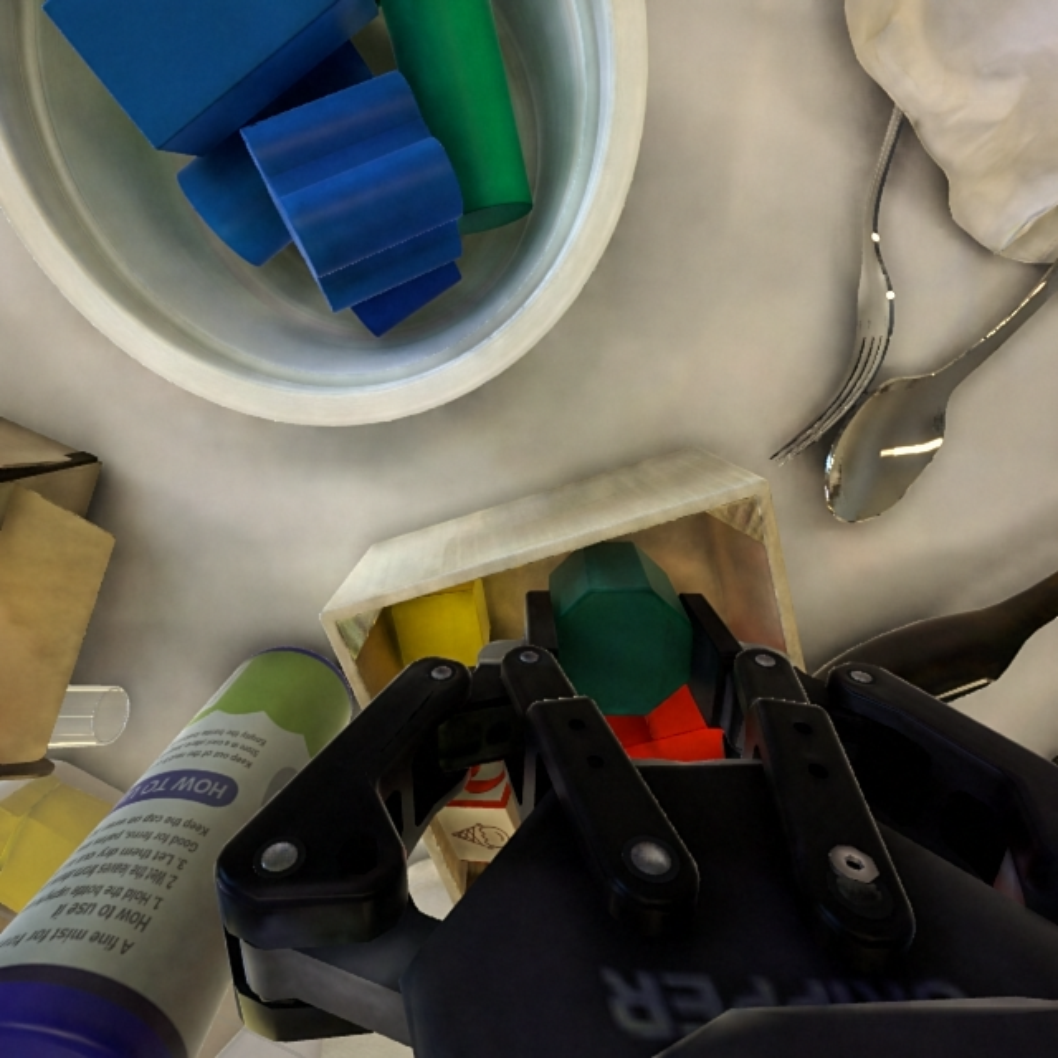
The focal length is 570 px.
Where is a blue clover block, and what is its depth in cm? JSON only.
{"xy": [395, 222], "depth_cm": 13.4}
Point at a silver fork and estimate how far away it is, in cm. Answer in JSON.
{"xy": [878, 313], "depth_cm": 18.7}
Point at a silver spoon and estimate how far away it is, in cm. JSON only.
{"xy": [858, 473], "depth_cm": 21.0}
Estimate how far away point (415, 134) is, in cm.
13.5
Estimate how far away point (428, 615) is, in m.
0.195
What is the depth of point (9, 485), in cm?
17.0
